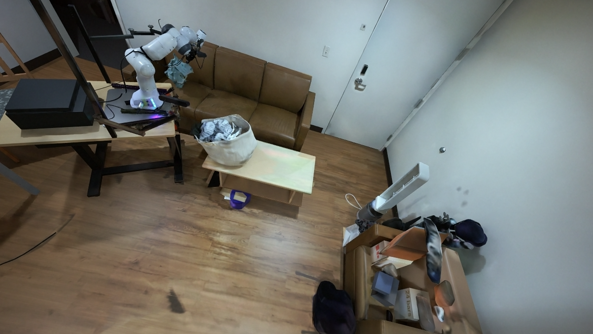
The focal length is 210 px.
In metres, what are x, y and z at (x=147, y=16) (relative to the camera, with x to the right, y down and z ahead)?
(-1.690, -1.711, 2.349)

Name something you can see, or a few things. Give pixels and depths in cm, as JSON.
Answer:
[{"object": "white laundry bag", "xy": [241, 144], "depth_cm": 176.4}, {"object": "dining chair", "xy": [17, 76], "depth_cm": 187.1}, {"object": "purple container", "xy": [241, 202], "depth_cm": 209.6}, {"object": "teal shirt", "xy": [177, 75], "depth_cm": 216.9}, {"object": "coffee table", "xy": [289, 178], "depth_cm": 204.7}]

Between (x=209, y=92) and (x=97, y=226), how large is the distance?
5.781ft

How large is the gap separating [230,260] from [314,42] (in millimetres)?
2411

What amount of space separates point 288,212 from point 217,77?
6.054 ft

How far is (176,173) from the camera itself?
7.135 ft

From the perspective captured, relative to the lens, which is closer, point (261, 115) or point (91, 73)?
point (261, 115)

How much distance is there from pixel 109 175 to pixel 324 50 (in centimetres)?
261.6

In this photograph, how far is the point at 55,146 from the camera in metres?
1.498

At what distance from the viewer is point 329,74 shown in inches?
100.35

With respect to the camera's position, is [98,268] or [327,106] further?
[327,106]

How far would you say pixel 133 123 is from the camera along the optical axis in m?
1.553

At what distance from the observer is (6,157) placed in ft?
6.401

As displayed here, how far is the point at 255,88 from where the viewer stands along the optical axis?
8.465ft

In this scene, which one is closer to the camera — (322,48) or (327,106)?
(322,48)

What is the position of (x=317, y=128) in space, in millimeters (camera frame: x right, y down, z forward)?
(319, -599, 3203)

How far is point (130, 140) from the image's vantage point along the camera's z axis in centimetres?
237.1

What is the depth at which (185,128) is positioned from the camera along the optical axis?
8.247 feet
